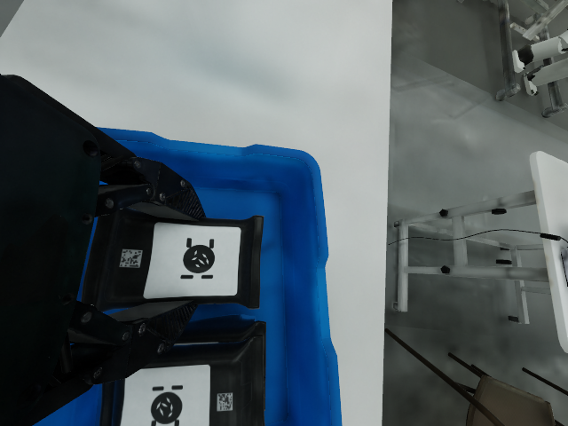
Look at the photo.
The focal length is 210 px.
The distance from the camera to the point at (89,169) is 6.8 centimeters.
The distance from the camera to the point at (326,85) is 41.1 centimeters.
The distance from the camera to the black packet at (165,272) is 15.6 centimeters.
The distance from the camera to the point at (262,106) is 36.2 centimeters.
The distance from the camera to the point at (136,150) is 19.4 centimeters.
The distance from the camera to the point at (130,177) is 11.2 centimeters.
